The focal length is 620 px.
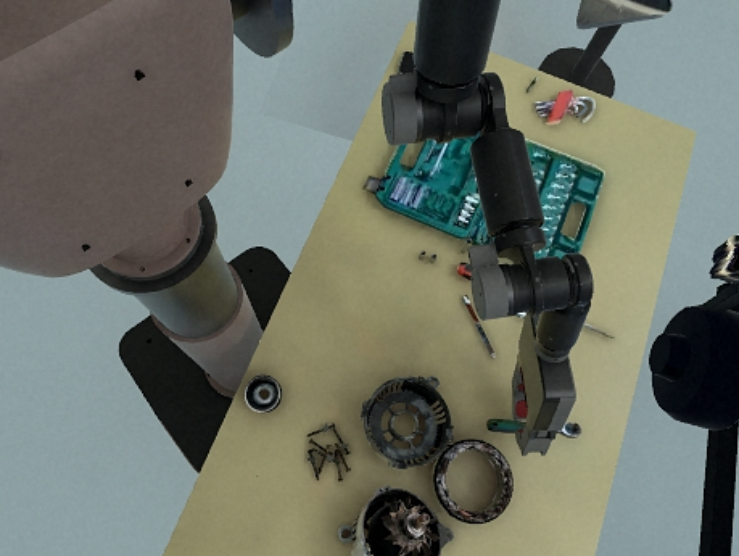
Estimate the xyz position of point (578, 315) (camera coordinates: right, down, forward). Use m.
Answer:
(0.240, 0.042, 0.712)

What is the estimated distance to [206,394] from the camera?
156.4cm

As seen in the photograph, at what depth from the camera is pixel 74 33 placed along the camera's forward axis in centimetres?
34.5

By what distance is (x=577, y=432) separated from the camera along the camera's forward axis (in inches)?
40.08

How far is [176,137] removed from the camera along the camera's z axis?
1.570 ft

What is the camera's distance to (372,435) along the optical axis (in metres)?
1.01

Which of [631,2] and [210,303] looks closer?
[210,303]

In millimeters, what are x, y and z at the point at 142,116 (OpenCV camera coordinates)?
(-160, -114, 431)

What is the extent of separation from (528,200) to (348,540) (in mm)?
620

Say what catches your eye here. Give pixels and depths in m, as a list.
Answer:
- stator ring (458, 513): 0.965 m
- black pulley (274, 400): 1.035 m

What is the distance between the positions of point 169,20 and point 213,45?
56 mm

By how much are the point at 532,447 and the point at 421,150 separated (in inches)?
23.02

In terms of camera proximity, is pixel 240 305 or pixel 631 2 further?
pixel 631 2

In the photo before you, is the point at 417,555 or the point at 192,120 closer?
the point at 192,120

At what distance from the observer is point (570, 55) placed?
2225mm

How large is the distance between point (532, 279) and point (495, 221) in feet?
0.26

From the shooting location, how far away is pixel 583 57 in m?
2.08

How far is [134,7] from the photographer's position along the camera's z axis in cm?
35.7
